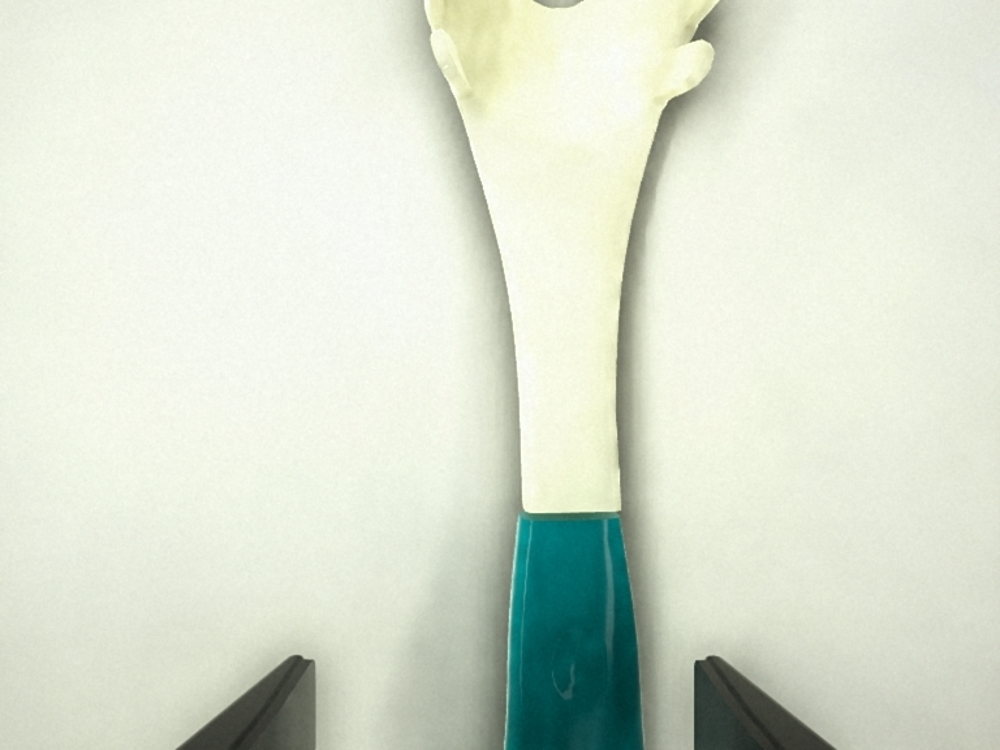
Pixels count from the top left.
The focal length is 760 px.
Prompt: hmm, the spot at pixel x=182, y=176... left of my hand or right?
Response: left

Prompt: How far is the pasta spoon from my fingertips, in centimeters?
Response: 6.4

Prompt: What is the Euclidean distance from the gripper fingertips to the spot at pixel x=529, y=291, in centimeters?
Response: 4.7

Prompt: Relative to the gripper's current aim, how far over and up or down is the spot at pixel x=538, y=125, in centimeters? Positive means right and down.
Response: 0.4, -6.6

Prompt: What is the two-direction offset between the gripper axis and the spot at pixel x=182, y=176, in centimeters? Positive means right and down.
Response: -4.2, -6.2

